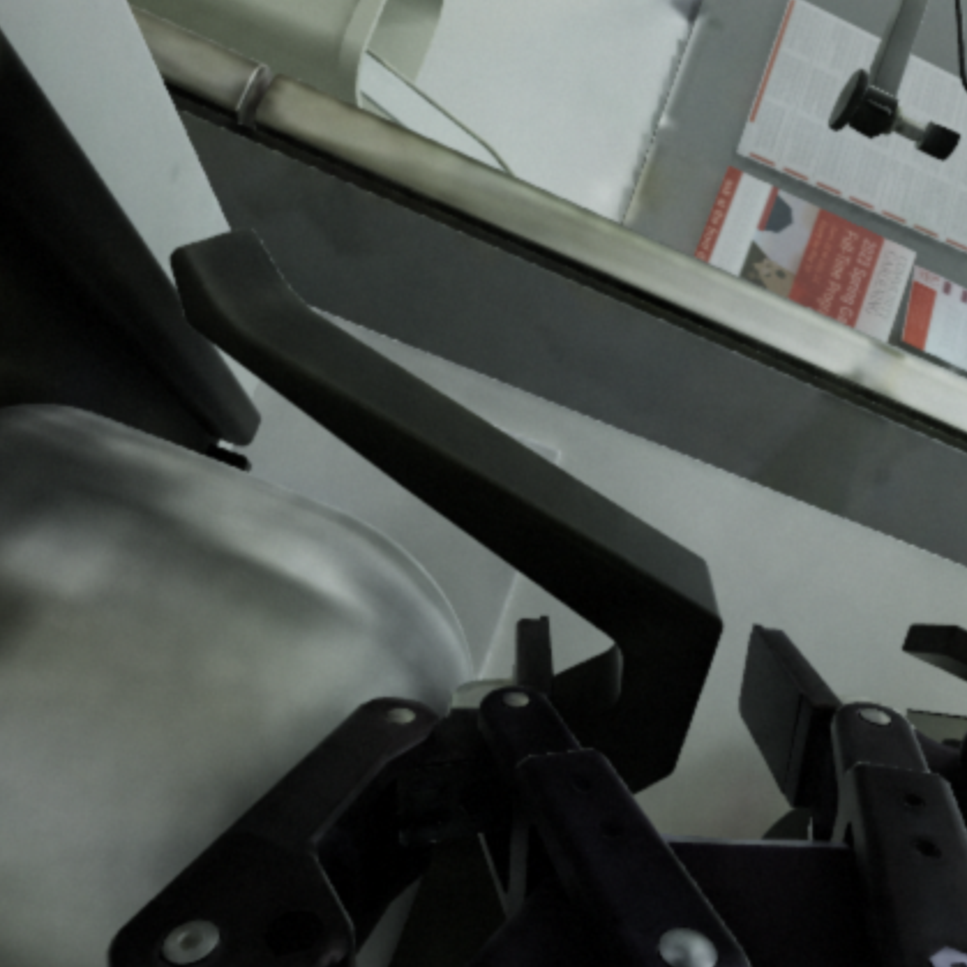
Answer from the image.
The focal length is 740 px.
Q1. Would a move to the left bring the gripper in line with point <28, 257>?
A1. Yep.

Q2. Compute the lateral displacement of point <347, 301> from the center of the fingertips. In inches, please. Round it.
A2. Estimate: 6 in left.

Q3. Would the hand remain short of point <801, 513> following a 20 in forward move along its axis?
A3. Nope.

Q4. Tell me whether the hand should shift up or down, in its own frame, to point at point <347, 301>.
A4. It's up.

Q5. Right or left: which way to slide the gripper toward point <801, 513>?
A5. For point <801, 513>, it's right.

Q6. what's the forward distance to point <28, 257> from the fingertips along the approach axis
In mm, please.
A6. 14 mm or so.

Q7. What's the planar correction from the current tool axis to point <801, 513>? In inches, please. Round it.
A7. It's 5 in right and 1 in down.

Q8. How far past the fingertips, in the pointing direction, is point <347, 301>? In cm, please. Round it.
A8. Roughly 36 cm ahead of the tips.

